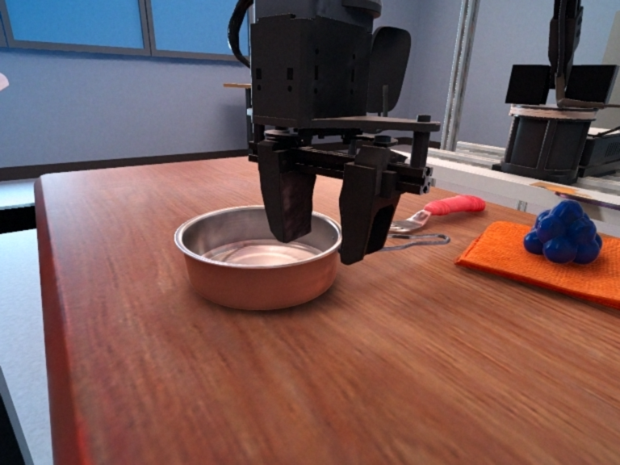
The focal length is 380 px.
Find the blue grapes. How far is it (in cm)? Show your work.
Position in the image: (573, 240)
Edge pixels: (554, 262), (579, 203)
Size in pixels = sqrt((579 - 554)**2 + (262 - 203)**2) = 64 px
True size ~ 4.1 cm
Distance from the camera = focal length * true size / size in pixels = 380 * 4.1 / 64 = 24.3 cm
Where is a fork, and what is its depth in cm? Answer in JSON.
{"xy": [462, 201], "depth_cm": 34.6}
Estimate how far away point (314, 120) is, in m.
0.143
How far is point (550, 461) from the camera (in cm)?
12.3
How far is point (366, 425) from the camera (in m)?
0.134
